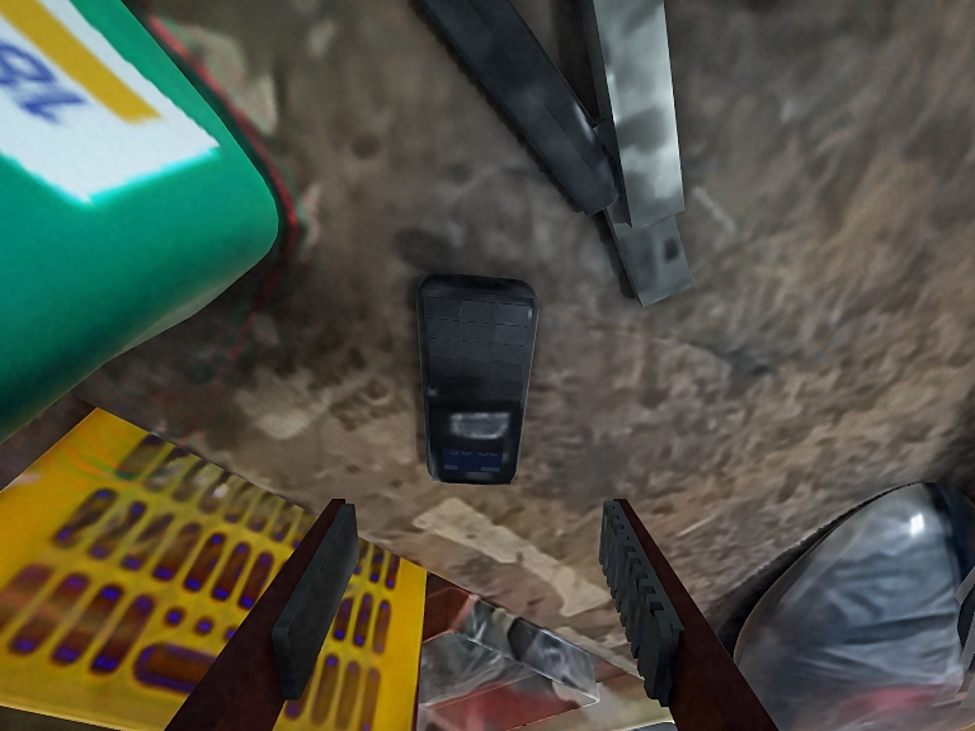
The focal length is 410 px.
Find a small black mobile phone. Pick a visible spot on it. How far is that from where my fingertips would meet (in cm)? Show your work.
Where the fingertips would meet: pixel (479, 529), depth ≈ 11.8 cm
Small black mobile phone: pixel (464, 339), depth ≈ 16.6 cm
Forward = object depth - fingertip depth = 16.6 - 11.8 = 4.8 cm
Right of the fingertips ≈ -0.7 cm
Down from the fingertips ≈ -5.8 cm
Straight-line distance = sqrt(forward^2 + right^2 + down^2) = sqrt(4.8^2 + (-0.7)^2 + (-5.8)^2) = 7.6 cm
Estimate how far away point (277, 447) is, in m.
0.218
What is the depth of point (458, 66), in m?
0.124
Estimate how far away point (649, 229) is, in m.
0.145
